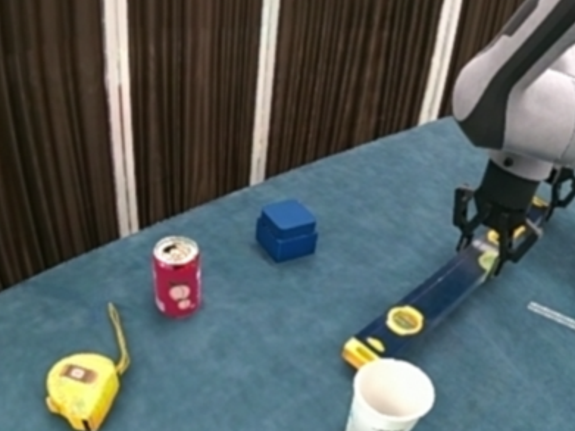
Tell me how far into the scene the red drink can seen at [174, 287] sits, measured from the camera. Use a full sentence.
The distance from the camera to the red drink can seen at [174, 287] is 52.6 cm.
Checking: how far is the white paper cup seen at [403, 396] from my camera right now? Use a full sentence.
The z-distance from the camera to the white paper cup seen at [403, 396] is 44.8 cm.
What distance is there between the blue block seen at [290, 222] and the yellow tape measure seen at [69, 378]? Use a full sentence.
Taking depth into account, the blue block seen at [290, 222] and the yellow tape measure seen at [69, 378] are 33.9 cm apart.
